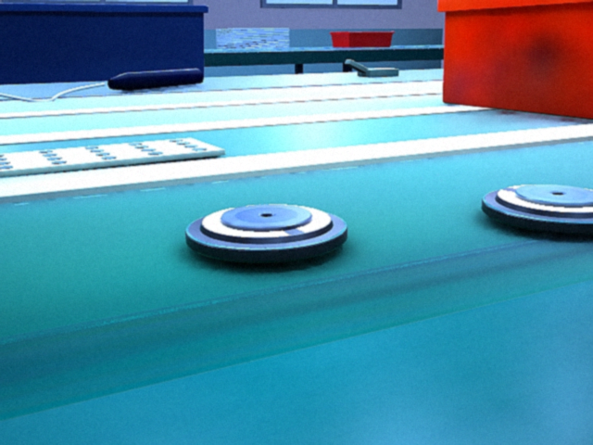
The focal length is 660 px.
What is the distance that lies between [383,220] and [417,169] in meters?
0.098

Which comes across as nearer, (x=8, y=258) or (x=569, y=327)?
(x=569, y=327)

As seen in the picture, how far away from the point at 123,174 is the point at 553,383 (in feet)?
0.752

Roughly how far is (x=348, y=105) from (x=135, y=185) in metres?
0.370

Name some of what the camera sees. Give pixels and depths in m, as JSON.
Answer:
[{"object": "dark cylinder", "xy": [171, 77], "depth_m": 0.857}]

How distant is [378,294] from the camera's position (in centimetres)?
16.8

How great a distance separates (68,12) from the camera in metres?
1.108

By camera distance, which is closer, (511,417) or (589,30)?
(511,417)

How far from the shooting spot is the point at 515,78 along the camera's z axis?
53.7 centimetres

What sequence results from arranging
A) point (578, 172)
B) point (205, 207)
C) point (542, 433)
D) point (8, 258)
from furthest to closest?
1. point (578, 172)
2. point (205, 207)
3. point (8, 258)
4. point (542, 433)

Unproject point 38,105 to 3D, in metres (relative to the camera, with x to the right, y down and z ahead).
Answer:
(-0.261, -0.118, 0.669)

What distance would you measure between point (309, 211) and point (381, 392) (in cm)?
10.2

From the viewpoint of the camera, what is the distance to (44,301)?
166mm

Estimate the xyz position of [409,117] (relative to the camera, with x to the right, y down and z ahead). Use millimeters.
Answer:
(90, -84, 527)

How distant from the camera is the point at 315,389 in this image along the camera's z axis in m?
0.121

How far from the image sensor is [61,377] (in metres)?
0.128

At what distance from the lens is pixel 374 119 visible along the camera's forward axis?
1.699 ft

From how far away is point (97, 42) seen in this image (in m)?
1.141
